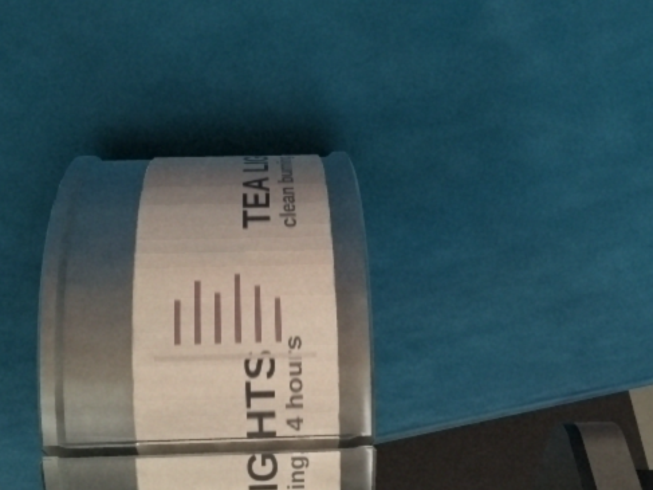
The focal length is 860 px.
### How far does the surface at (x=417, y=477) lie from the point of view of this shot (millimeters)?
About 315 mm

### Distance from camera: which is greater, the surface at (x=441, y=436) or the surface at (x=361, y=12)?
The surface at (x=441, y=436)

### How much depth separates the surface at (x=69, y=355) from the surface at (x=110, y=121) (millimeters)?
About 30 mm

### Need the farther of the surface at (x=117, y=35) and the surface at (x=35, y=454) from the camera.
The surface at (x=35, y=454)

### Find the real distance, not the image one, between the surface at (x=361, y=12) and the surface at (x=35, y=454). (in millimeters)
About 171 mm

